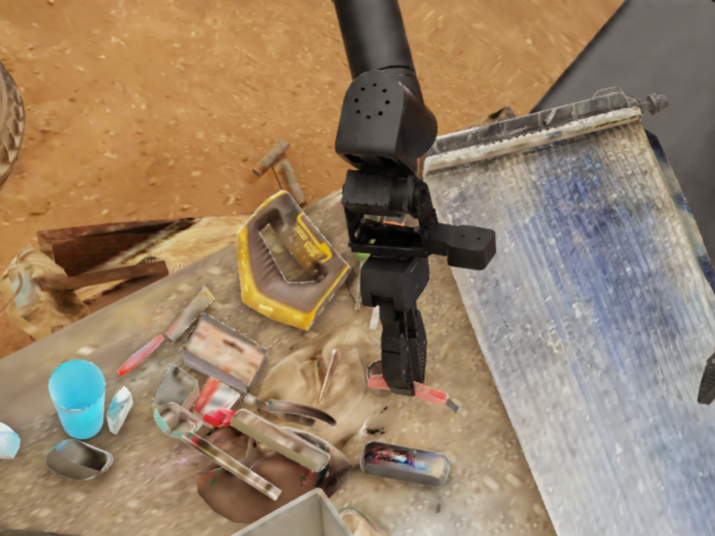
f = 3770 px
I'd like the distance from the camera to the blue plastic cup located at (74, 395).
Approximately 4.57 metres.
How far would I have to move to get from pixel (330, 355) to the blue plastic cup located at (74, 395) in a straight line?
Around 0.32 metres, point to point.
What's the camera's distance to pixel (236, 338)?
It's 4.59 metres away.
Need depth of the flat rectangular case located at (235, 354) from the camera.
I'd estimate 4.58 metres.
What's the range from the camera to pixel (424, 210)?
Roughly 4.35 metres from the viewpoint.
